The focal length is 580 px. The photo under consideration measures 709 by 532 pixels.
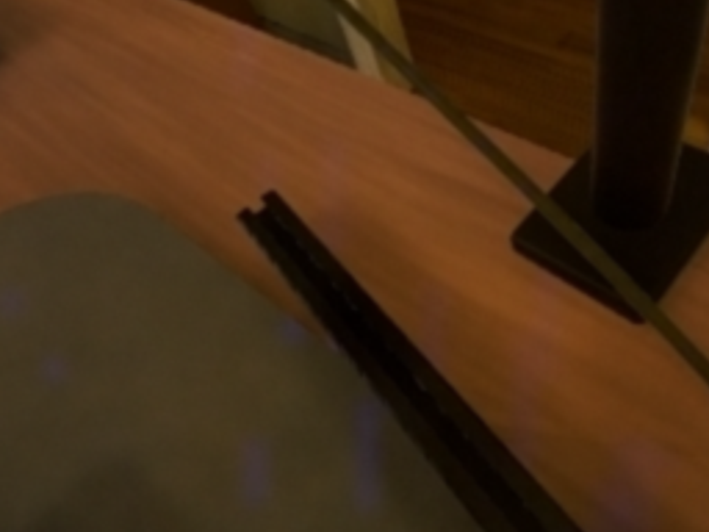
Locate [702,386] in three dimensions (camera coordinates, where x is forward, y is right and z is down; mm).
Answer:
(183, 116, 39)

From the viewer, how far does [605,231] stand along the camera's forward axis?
21.2cm

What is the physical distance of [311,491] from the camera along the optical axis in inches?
7.96

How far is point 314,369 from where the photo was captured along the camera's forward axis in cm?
22.5

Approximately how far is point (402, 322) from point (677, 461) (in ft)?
0.342

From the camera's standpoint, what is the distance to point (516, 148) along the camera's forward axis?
25.6 centimetres

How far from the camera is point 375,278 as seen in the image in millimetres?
244

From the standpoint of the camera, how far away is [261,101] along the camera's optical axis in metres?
0.327

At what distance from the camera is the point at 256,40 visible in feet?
1.182

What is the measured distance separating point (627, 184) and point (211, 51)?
0.910 feet

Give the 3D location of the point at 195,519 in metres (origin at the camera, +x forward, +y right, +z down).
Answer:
(0.210, -0.051, 0.083)

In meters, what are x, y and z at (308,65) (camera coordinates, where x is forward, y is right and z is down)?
(0.332, -0.024, -0.118)

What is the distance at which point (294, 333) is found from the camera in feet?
0.772

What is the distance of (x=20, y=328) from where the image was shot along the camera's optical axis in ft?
0.923
